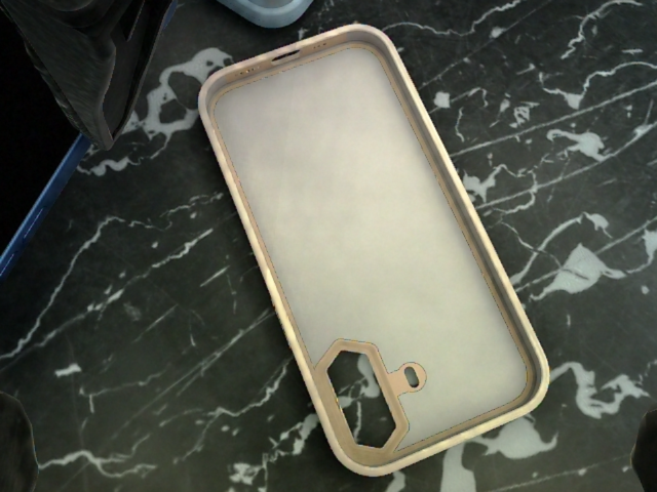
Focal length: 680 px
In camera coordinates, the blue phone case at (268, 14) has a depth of 256 millimeters.
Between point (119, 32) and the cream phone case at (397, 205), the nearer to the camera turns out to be point (119, 32).
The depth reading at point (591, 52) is 263 millimeters.
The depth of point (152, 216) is 249 millimeters.
